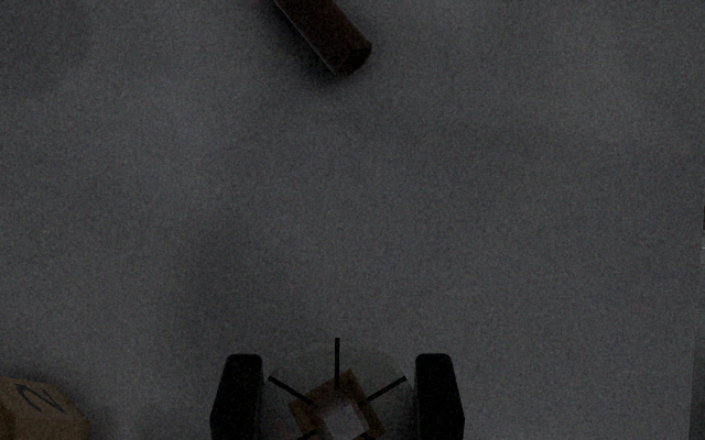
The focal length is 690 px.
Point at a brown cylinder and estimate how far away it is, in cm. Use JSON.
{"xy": [336, 45], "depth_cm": 25.6}
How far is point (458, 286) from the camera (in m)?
0.25
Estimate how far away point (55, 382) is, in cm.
23.8
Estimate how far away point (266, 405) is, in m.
0.13
